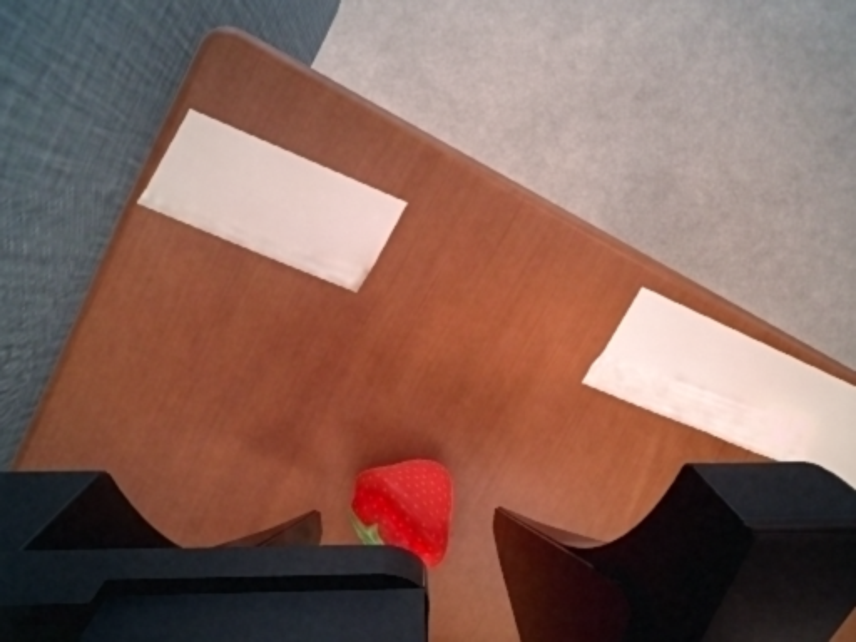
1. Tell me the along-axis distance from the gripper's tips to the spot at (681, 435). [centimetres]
2.9cm from the fingertips.
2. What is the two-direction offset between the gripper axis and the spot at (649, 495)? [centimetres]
Shift 10.9cm to the right and 1.5cm down.
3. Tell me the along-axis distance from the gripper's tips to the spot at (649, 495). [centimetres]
2.0cm from the fingertips.
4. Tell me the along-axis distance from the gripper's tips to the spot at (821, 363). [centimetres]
4.1cm from the fingertips.
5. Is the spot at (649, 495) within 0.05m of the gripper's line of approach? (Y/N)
N.
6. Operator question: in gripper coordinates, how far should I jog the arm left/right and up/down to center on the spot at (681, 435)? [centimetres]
Move the gripper 12.2cm to the right and 1.1cm up.
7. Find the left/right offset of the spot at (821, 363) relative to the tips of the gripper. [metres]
Probably 0.187m to the right.
